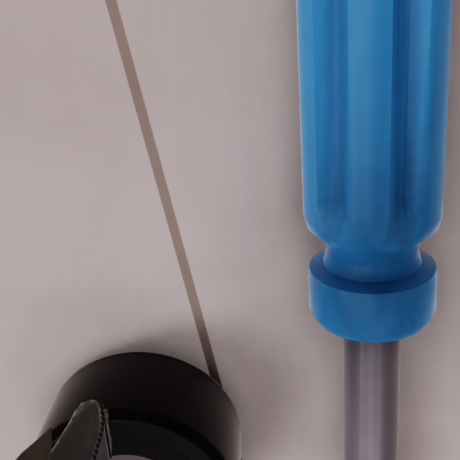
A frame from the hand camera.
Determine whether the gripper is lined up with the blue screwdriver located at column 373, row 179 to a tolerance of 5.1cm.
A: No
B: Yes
B

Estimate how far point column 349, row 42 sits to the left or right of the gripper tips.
right by 0.7cm

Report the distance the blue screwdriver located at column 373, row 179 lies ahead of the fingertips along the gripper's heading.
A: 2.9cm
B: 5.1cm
A

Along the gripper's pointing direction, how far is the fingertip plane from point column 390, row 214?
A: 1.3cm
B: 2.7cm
B

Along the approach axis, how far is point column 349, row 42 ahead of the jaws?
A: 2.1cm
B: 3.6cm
B

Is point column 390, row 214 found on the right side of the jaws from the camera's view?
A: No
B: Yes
B

